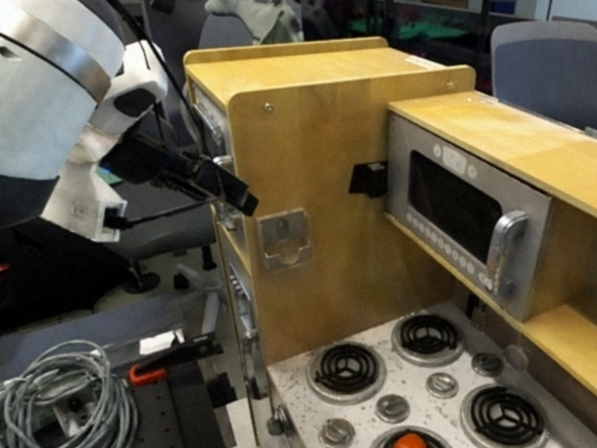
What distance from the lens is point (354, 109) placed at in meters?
0.677

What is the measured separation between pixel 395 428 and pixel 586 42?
146.4cm

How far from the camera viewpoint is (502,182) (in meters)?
0.497

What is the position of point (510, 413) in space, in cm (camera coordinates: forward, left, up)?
(68.3, -32.5, -29.1)

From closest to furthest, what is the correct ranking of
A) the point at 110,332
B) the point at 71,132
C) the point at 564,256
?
the point at 71,132 → the point at 564,256 → the point at 110,332

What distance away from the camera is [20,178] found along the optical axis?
33.5cm

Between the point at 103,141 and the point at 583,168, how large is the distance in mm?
462

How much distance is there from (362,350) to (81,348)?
0.416 m

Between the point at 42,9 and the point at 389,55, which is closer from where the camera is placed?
the point at 42,9

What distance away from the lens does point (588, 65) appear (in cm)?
149.8

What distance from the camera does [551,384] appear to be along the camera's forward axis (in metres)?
0.708

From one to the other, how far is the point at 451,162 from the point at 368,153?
164 millimetres

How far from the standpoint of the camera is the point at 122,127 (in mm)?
461

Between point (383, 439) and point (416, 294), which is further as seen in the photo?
point (416, 294)

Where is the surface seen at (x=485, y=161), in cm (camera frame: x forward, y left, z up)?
(52.1, -21.3, 7.1)

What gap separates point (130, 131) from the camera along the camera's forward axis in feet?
1.592

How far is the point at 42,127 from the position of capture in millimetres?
337
